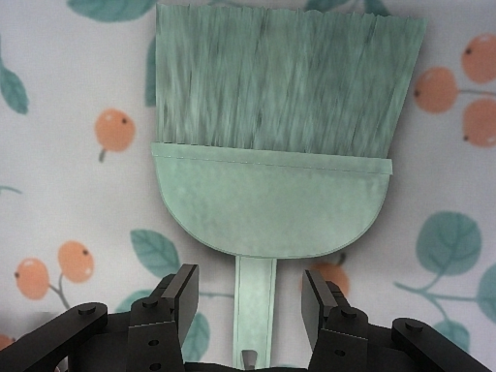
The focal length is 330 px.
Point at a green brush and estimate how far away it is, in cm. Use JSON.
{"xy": [338, 89], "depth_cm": 14.3}
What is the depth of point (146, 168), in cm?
16.7
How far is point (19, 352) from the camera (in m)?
0.081
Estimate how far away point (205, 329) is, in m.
0.174
